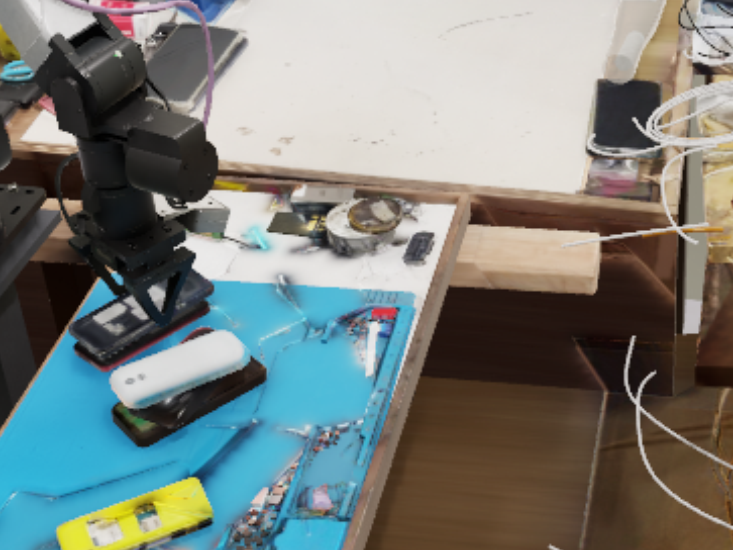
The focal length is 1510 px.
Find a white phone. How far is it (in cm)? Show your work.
Position in the image: (134, 387)
Endpoints: (115, 394), (242, 343)
Size in the image = sqrt((242 - 115)^2 + (394 - 343)^2) = 137 px
Actual size ≈ 11.9 cm
Depth = focal length * actual size / size in the image = 1510 * 11.9 / 137 = 131.2 cm
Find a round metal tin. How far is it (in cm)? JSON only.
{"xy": [342, 237], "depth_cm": 155.1}
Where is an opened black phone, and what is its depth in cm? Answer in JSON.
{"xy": [110, 338], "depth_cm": 139.8}
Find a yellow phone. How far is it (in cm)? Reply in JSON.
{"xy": [174, 500], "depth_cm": 124.7}
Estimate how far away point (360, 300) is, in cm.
148.7
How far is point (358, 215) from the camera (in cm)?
156.8
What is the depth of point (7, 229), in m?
1.543
